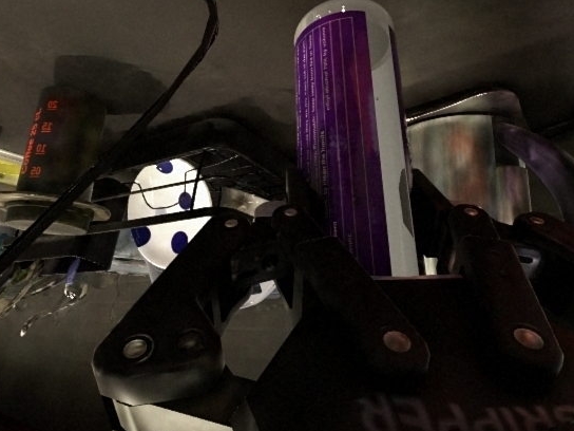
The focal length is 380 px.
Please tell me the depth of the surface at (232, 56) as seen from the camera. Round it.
The depth is 13 inches.
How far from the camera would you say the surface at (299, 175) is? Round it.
The camera is 6 inches from the surface at (299, 175).
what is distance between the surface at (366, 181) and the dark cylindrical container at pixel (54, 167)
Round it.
They're about 13 inches apart.
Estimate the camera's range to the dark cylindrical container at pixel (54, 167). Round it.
It's roughly 14 inches from the lens.
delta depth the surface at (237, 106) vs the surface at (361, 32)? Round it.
10 inches behind.
